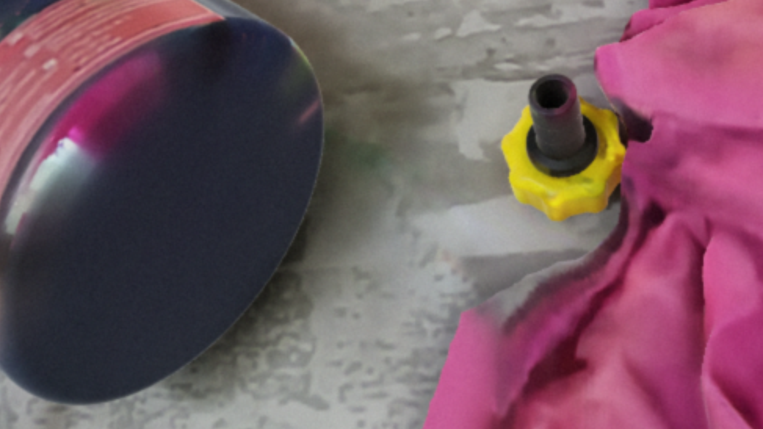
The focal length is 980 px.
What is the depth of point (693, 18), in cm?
29.0
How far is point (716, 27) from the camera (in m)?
0.285
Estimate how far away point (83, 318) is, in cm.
24.7
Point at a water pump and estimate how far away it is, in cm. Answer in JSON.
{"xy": [82, 240], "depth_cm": 23.2}
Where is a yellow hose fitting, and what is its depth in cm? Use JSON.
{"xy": [574, 136], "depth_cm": 27.6}
